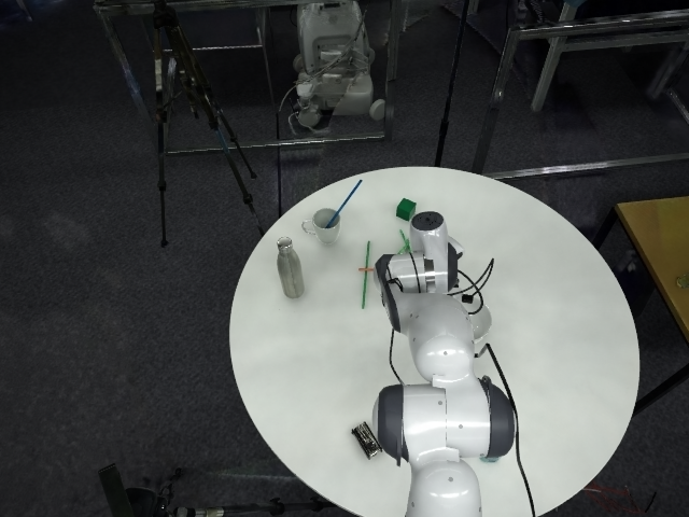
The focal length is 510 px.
Input: From where the camera sits, does the spot at pixel [177, 422] lie nearer than the silver metal bottle @ [292, 270]?
Output: No.
Input: Could you estimate how far the white mug @ [331, 232] is from the camera in feet?
Output: The picture puts the white mug @ [331, 232] at a depth of 5.3 feet.
Input: Tell me the distance between the camera and the spot at pixel [642, 413]. (Unit: feet)
Output: The spot at pixel [642, 413] has a depth from the camera of 6.8 feet.
Input: Tell me the distance from the viewpoint to the spot at pixel [222, 245]. (Unit: feet)
Output: Along the camera's viewing axis, the spot at pixel [222, 245] is 8.5 feet out.
Input: Which is farther from the spot the photo was taken from, the spot at pixel [52, 451] or the spot at pixel [127, 235]?
Output: Of the spot at pixel [52, 451] and the spot at pixel [127, 235], the more remote from the camera is the spot at pixel [127, 235].
Input: Checking: how far is the spot at pixel [222, 245] from the silver metal bottle @ [292, 270] in feet?
Output: distance from the spot at pixel [222, 245] to the silver metal bottle @ [292, 270] is roughly 4.2 feet
Input: I'm wondering how far the spot at pixel [109, 237] is from the white mug @ [331, 232]. (Unit: feet)
Output: The distance separating the white mug @ [331, 232] and the spot at pixel [109, 237] is roughly 5.2 feet.
